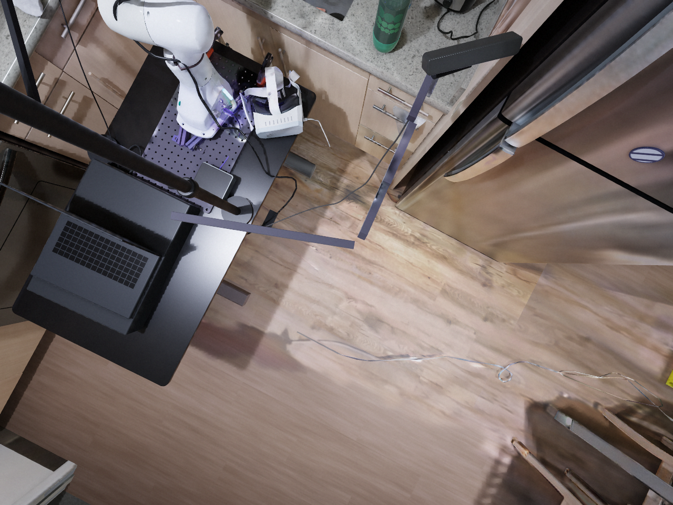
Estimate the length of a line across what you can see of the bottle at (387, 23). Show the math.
True span: about 8.2 cm
Endpoints: (375, 20), (402, 28)
Span in the image = sqrt((402 - 375)^2 + (28 - 20)^2) = 28 px
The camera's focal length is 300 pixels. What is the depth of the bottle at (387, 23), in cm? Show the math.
Distance from the camera = focal length * true span / span in the image = 300 * 8.2 / 28 = 87.9 cm
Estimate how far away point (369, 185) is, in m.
1.84
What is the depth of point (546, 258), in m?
1.36
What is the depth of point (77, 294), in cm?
95.5
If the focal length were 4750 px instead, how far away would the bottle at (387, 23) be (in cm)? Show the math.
Distance from the camera = focal length * true span / span in the image = 4750 * 8.2 / 28 = 1391.1 cm
